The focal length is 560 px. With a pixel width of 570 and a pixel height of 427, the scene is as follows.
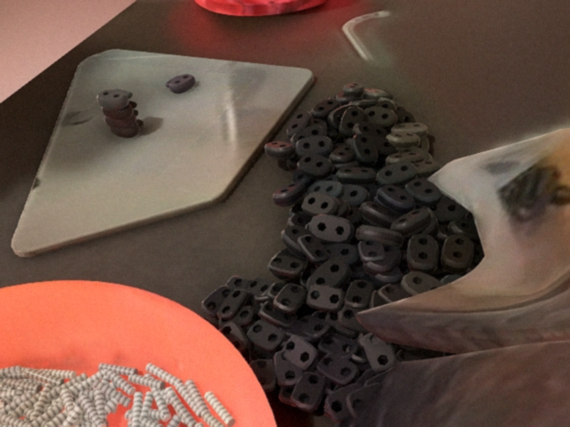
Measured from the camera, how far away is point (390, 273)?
249 mm

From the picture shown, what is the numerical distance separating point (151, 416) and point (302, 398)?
5.7cm

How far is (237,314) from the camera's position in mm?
248

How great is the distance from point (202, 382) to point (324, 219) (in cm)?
10.0

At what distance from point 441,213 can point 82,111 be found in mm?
274

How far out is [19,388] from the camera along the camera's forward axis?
0.225 m

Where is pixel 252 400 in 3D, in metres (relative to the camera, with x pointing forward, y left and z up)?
(0.196, 0.011, -0.065)

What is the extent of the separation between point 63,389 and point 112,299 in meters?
0.039

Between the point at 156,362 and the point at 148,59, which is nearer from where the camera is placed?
the point at 156,362

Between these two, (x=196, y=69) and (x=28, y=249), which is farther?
(x=196, y=69)

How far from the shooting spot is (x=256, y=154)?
0.357 meters

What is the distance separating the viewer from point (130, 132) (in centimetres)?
37.4

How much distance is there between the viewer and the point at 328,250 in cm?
26.6

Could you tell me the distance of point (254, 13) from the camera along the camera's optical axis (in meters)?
0.554

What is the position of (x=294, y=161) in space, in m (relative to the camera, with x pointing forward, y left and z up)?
(0.338, -0.006, 0.031)

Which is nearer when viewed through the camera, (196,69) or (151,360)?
(151,360)

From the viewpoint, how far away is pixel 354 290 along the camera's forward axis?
0.244 m
